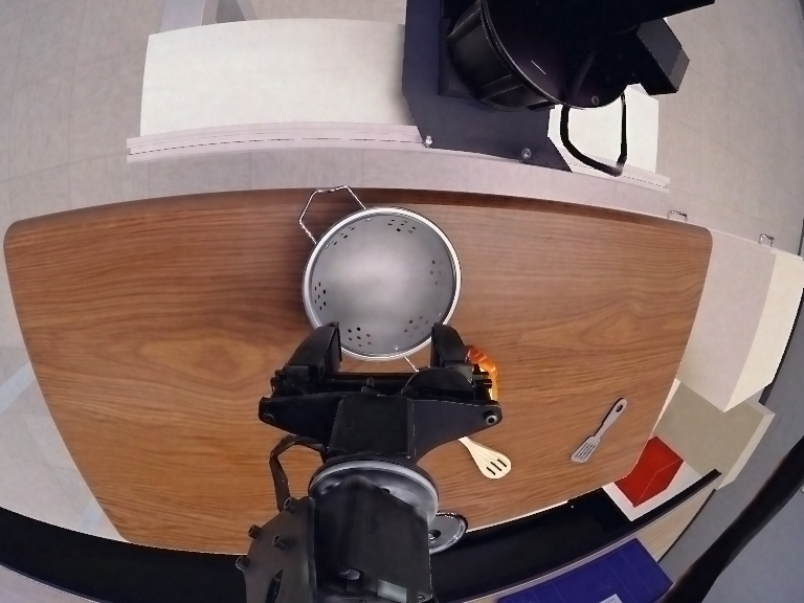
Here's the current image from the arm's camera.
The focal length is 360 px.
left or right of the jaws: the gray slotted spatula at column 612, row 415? Right
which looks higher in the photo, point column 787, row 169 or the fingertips Point column 787, row 169
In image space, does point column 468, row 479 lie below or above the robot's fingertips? Below
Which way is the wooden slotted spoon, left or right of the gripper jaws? Right
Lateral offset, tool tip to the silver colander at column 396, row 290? Right: 0.2 inches
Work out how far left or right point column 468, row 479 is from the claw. Right: 3.2 inches
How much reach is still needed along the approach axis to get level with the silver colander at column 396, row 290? 2.1 inches
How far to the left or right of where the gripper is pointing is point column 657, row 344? Right: 12.5 inches
